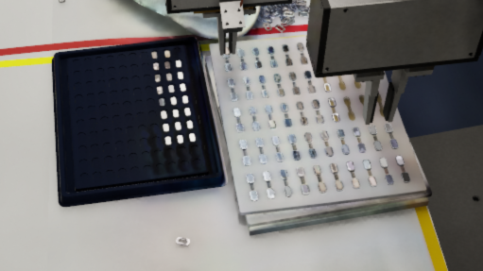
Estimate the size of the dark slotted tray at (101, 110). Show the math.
True size ≈ 20.3 cm
Edges: (54, 130), (213, 110)
Size in the image = √((213 − 54)² + (130 − 110)²) = 160 px
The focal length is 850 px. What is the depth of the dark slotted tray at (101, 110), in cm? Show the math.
Distance = focal length × true size ÷ size in the image = 850 × 20.3 ÷ 160 = 107.8 cm
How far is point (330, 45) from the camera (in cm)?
73.9
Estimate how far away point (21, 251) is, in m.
0.99
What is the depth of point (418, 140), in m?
1.58
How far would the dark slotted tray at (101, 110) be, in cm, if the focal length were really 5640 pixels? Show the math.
Distance = focal length × true size ÷ size in the image = 5640 × 20.3 ÷ 160 = 715.6 cm
